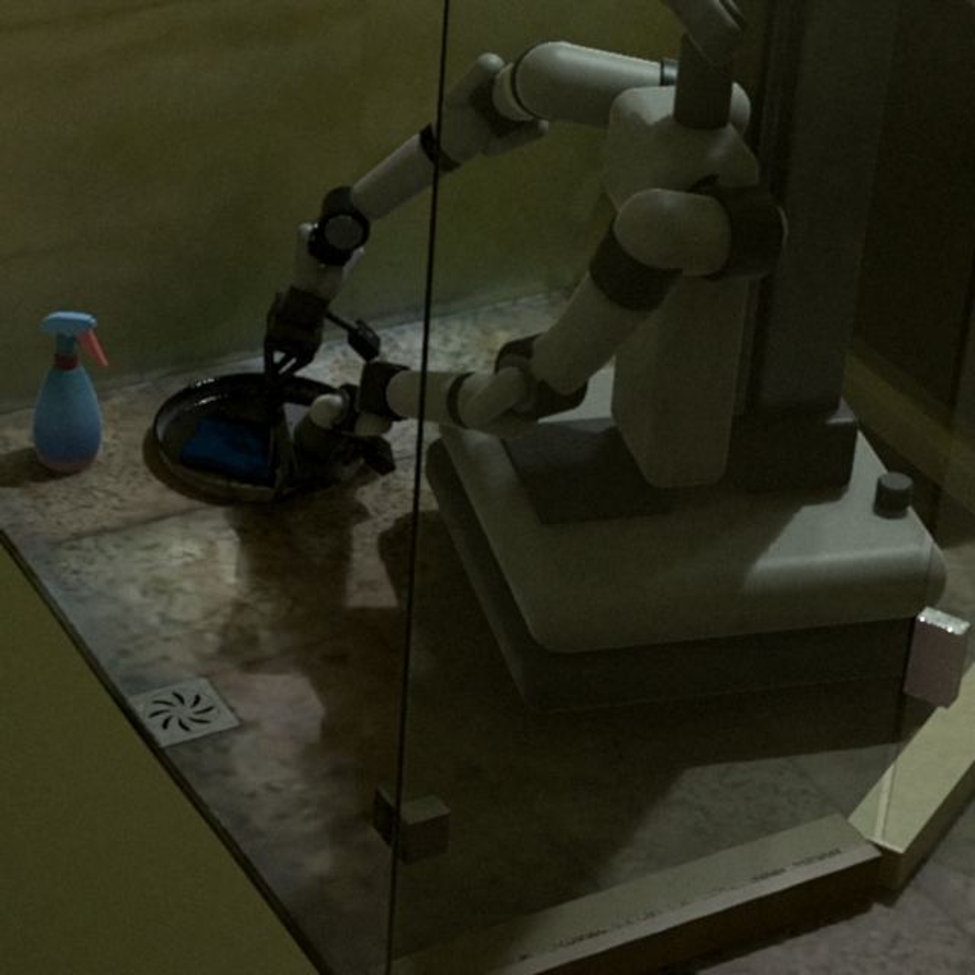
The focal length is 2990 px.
In this picture, how far from the camera is the floor drain grate located at (179, 721), in feet? No need to be exact.
11ft
In this image, is the light blue spray bottle located at (63, 444) narrower than 0.64ft? (Y/N)
Y
Tell me how far into the scene the blue cloth located at (224, 448) sits, measured from the camera. I need it in feet. No need to be exact.
12ft
